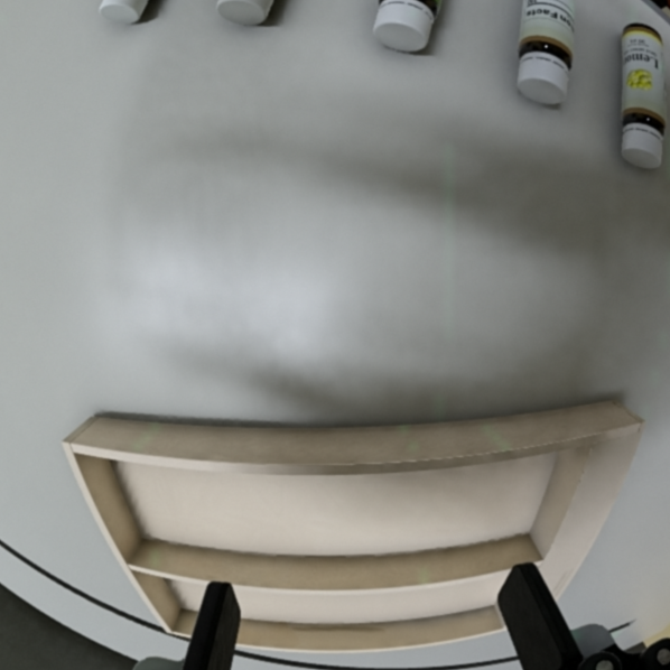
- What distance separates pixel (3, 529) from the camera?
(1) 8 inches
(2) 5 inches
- (1) 8 inches
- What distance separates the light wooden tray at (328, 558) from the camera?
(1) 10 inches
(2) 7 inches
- (2) 7 inches
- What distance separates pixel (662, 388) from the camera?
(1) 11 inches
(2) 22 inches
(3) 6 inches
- (3) 6 inches
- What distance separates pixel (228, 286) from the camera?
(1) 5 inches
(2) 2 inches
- (1) 5 inches
